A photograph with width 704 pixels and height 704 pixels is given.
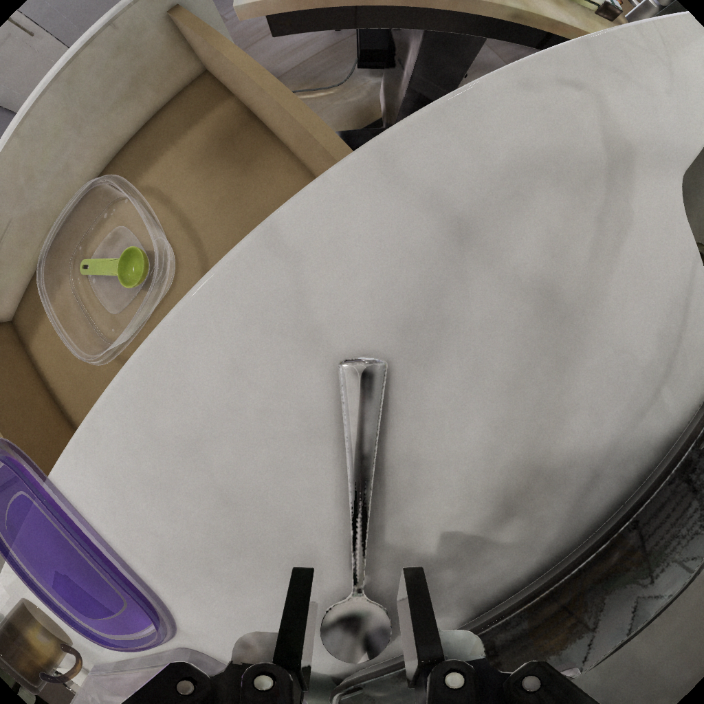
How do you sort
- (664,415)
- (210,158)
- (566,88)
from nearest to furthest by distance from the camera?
(566,88), (664,415), (210,158)

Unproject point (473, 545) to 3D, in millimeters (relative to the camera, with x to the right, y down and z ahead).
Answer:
(51, 82, 116)

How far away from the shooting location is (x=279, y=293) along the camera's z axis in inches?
3.84

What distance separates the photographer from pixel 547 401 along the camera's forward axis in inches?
4.12

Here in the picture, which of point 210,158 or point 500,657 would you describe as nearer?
point 500,657

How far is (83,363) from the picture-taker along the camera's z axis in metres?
0.308

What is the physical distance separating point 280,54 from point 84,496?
1.368 meters

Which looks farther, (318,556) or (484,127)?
(318,556)

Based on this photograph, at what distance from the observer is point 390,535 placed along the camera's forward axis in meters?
0.114

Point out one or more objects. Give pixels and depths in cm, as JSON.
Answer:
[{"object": "purple lid", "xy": [131, 612], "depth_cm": 12.9}, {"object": "green measuring spoon", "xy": [131, 273], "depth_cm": 28.6}, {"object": "silver spoon", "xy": [351, 626], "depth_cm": 12.5}]

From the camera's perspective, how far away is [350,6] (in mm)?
254

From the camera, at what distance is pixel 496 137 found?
88 millimetres

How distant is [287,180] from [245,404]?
9.87 inches

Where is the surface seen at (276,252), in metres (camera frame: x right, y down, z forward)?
(-0.023, -0.030, 0.095)

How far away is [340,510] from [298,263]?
87 millimetres

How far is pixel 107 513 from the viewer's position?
0.114 metres

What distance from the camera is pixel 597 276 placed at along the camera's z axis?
0.316 ft

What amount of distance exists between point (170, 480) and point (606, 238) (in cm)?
19.2
